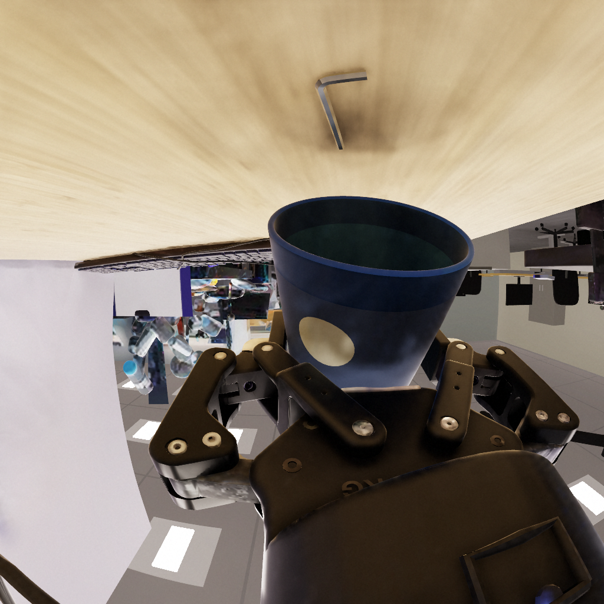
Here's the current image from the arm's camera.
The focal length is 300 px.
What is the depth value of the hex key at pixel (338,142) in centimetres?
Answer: About 12 cm
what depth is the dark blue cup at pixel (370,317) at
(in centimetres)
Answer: About 10 cm
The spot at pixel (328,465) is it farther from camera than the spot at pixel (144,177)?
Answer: No
